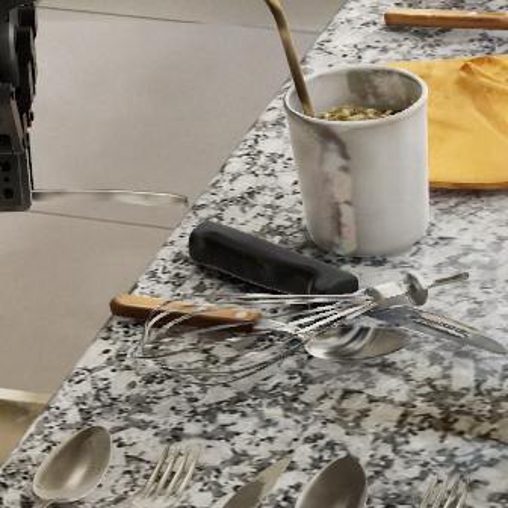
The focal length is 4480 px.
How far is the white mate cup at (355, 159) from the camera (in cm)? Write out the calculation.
Real span ~ 11.0 cm
Endpoints: (354, 63), (357, 256)
Span in the image = sqrt((357 - 354)**2 + (256 - 63)**2) = 193 px
Distance = focal length * real span / span in the image = 4480 * 11.0 / 193 = 255.3 cm
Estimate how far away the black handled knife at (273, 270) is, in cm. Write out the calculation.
Real span ~ 2.5 cm
Endpoints: (267, 288), (283, 246)
Span in the image = sqrt((283 - 267)**2 + (288 - 246)**2) = 45 px
Distance = focal length * real span / span in the image = 4480 * 2.5 / 45 = 248.9 cm
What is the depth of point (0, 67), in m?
2.308
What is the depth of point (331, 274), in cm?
241.0
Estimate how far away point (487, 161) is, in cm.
253.1
